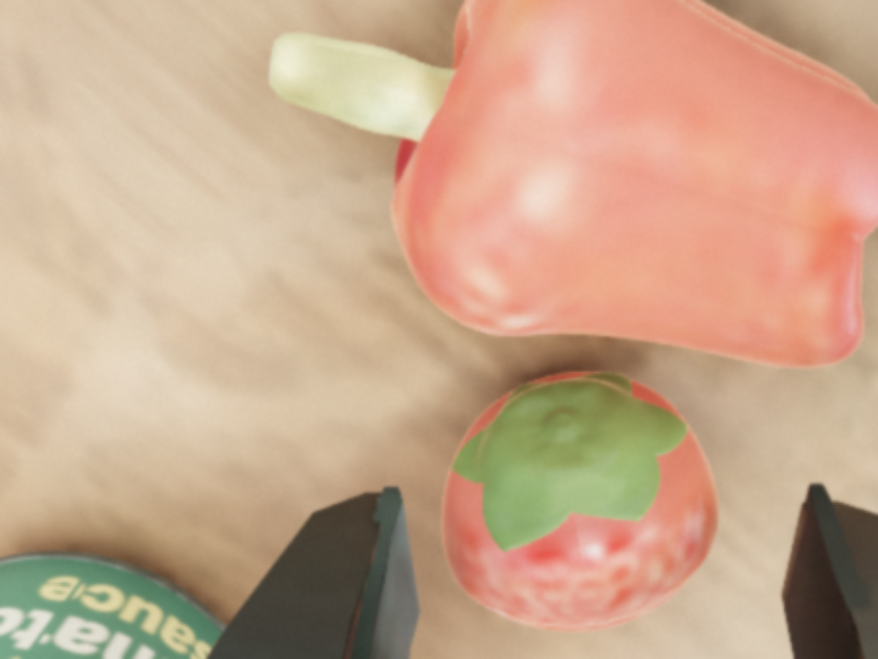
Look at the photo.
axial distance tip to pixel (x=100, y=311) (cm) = 3.4
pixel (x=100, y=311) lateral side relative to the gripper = left
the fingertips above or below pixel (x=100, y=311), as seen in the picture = below
